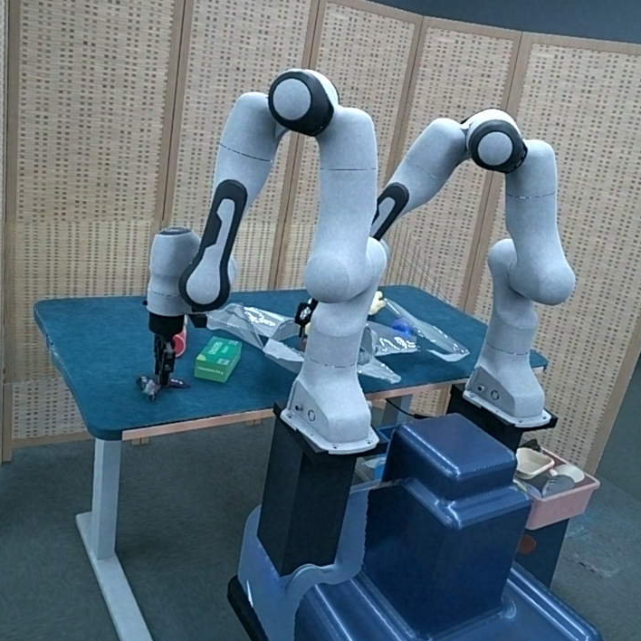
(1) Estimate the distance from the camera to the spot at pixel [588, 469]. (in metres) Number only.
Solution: 2.6
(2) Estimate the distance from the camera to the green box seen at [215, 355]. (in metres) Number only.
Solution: 1.5
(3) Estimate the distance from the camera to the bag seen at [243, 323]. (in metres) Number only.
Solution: 1.7
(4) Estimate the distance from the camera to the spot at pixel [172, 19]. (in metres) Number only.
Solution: 2.0
